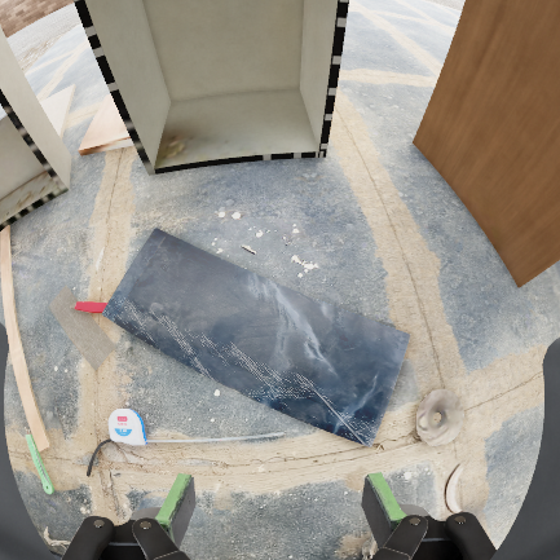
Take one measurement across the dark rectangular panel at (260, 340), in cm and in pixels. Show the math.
True span: about 19.8 cm
Opposite edges: (239, 392), (283, 286)
Apparent span = sqrt((283 - 239)^2 + (392 - 286)^2) = 115 px
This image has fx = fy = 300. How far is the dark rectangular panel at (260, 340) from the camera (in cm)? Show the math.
Depth = focal length * true span / apparent span = 300 * 19.8 / 115 = 51.7 cm
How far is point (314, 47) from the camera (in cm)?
50.3
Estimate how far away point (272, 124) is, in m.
0.681
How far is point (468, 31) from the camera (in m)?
0.350
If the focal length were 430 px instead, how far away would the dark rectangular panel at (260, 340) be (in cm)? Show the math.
Depth = focal length * true span / apparent span = 430 * 19.8 / 115 = 74.0 cm
